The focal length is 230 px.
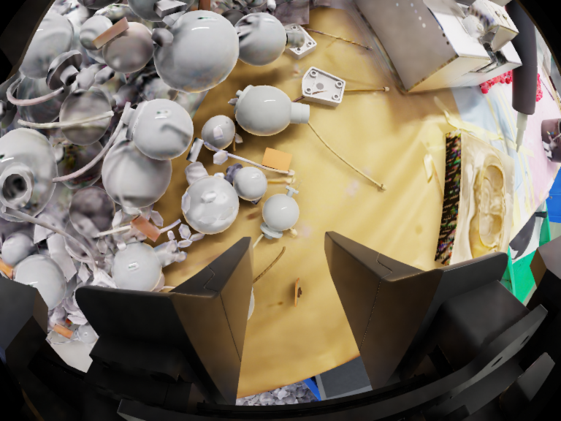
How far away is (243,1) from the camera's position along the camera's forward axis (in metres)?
0.115

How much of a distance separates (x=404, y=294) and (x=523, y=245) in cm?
95.0

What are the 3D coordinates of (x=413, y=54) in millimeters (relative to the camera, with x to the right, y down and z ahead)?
(103, -121, 127)

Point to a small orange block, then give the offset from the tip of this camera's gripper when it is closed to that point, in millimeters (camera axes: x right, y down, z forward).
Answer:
(274, 159), offset (-8, -52, 46)

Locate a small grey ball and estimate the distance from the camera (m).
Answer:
(280,215), 0.137 m

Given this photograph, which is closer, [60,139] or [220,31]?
[220,31]

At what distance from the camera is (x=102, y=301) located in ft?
0.111

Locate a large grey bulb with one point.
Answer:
[261, 115]

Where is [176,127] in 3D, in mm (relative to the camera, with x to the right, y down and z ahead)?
(-35, -27, 67)

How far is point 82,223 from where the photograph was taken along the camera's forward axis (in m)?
0.084

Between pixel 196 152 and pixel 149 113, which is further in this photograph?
pixel 196 152

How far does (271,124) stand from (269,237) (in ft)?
0.238

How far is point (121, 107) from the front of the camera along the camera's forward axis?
0.093m

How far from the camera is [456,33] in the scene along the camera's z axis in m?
0.087

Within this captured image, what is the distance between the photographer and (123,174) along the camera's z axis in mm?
74

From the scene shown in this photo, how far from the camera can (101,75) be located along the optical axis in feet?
0.173

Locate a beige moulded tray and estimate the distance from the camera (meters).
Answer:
[477, 231], 0.143 meters

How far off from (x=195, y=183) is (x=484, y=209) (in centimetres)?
24.5

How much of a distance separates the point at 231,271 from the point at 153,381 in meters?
0.041

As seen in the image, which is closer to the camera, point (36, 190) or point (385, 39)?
point (36, 190)

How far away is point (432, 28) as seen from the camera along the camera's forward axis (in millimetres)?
93
